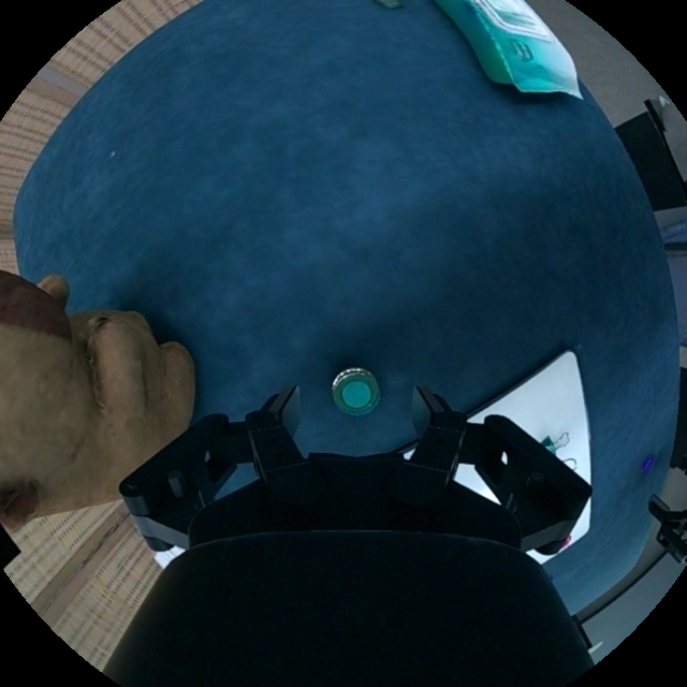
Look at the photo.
<question>How far from the teal disc at (353, 384) is the point at (360, 216), in centimeters? Return JSON.</question>
<answer>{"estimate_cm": 10.9}</answer>
<question>how far away is the point at (428, 338) from the point at (471, 483)
Answer in centimeters. Return JSON.</question>
<answer>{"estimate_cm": 13.1}</answer>
<question>Is the camera more than 10 centimeters away from the teal disc at (353, 384)? Return JSON.</question>
<answer>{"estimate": true}</answer>
<question>dist the point at (139, 129) to the point at (129, 214), in centimeters? Return JSON.</question>
<answer>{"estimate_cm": 8.9}</answer>
<question>camera to the point at (360, 216) distance pls
Answer in centimeters. Return JSON.</question>
<answer>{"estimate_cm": 16.9}</answer>
